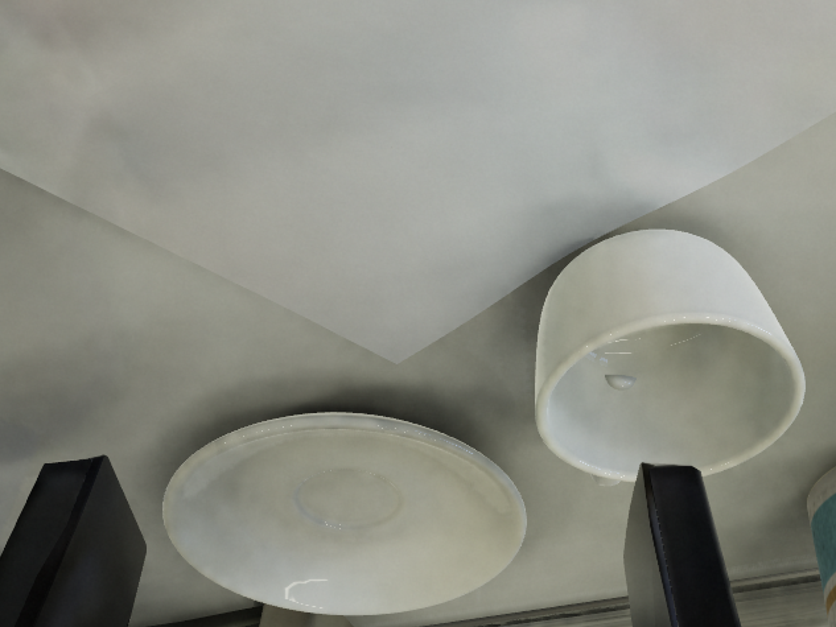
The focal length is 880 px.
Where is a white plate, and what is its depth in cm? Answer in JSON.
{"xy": [403, 508], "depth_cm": 30.9}
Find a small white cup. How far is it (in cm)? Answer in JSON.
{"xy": [678, 310], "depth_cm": 18.8}
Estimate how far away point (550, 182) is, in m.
0.221
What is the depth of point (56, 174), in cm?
21.6
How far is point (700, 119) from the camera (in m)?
0.209
